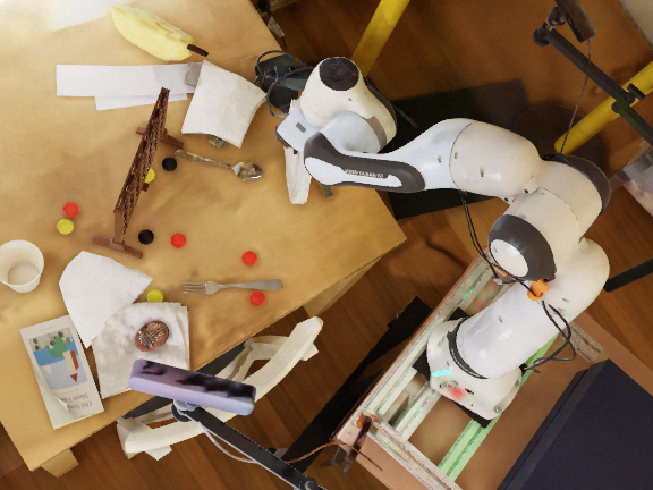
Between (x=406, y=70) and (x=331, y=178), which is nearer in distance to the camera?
(x=331, y=178)

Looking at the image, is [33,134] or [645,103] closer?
[33,134]

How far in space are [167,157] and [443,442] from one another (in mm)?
846

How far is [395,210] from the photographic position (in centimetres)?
284.4

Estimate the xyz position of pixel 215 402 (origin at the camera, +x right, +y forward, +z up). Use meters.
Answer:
(-0.150, 1.238, -0.213)

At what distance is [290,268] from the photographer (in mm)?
1938

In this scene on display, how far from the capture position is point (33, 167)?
6.167 ft

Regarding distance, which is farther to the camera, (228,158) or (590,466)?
(228,158)

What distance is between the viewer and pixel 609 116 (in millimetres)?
2652

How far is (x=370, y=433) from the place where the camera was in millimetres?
1874

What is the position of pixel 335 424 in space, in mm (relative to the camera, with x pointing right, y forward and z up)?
(23, 2472, -490)

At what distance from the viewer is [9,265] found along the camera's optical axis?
1796 mm

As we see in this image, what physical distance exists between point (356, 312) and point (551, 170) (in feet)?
4.737

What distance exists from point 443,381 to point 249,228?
524 mm

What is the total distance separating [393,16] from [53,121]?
866 mm

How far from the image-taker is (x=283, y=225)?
6.435ft

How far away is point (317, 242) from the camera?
196.7 centimetres
